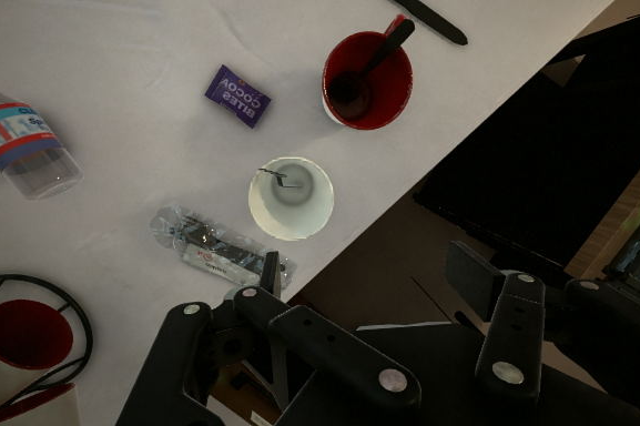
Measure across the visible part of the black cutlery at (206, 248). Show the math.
Physical size ≈ 7.3 cm
Opposite edges: (197, 269), (219, 223)
Size in pixels = √((219 − 197)² + (269 − 223)²) = 51 px
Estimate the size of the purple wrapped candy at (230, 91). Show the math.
Physical size ≈ 7.1 cm
Opposite edges: (213, 79), (262, 114)
Size in pixels = √((262 − 213)² + (114 − 79)²) = 60 px
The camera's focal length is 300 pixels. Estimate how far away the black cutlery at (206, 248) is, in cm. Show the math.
Depth = focal length × physical size ÷ size in pixels = 300 × 7.3 ÷ 51 = 42.9 cm
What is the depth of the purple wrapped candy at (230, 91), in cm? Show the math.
Depth = focal length × physical size ÷ size in pixels = 300 × 7.1 ÷ 60 = 35.5 cm
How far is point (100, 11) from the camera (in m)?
0.348
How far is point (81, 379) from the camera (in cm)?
46.0
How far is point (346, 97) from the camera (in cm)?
36.8
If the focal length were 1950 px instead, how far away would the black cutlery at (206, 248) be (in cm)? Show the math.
Depth = focal length × physical size ÷ size in pixels = 1950 × 7.3 ÷ 51 = 279.1 cm
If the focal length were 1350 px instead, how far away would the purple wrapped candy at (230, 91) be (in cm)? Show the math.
Depth = focal length × physical size ÷ size in pixels = 1350 × 7.1 ÷ 60 = 159.8 cm
